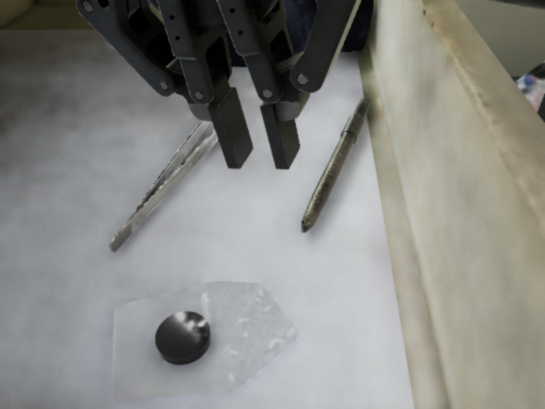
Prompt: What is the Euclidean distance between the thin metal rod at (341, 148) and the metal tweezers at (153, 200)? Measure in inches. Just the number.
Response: 4.7

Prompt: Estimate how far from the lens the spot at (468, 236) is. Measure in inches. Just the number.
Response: 6.0

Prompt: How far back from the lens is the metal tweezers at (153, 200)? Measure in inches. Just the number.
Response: 10.2

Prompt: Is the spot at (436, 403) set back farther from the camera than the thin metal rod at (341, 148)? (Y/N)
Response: N

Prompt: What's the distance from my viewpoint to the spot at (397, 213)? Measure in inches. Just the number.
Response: 9.9

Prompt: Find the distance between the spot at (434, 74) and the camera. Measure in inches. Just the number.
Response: 7.8

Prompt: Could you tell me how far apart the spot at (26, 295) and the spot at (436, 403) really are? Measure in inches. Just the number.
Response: 7.5

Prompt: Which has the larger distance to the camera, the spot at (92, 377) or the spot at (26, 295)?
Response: spot at (26, 295)

